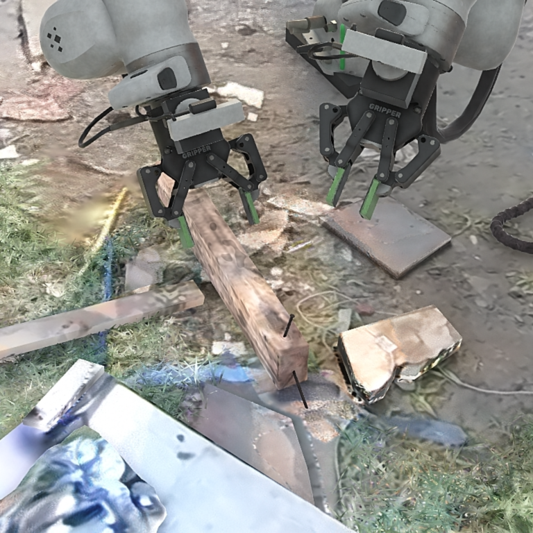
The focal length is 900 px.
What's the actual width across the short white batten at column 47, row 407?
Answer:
1.1 inches
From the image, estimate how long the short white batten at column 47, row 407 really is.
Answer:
3.5 inches
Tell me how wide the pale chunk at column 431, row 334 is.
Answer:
3.1 inches
